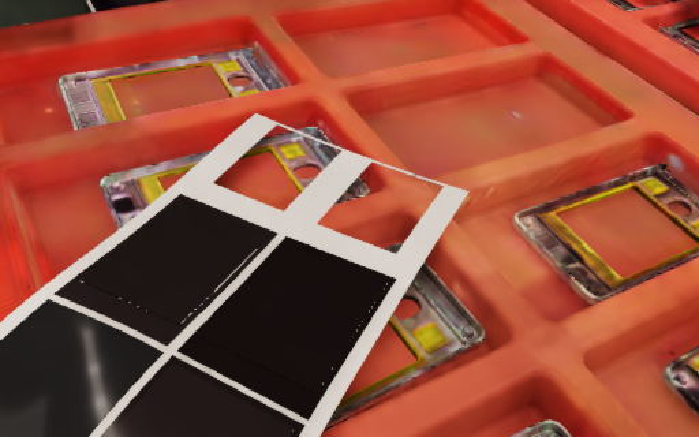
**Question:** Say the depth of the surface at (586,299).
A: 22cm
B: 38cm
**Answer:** A

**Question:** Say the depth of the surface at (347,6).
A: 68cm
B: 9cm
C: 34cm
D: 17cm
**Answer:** C

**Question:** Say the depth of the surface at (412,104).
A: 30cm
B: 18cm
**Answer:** A

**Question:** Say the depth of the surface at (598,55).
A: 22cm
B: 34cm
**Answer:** B

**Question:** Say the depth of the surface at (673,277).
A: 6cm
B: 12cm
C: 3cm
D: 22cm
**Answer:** D

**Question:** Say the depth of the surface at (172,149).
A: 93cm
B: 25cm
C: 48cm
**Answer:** B

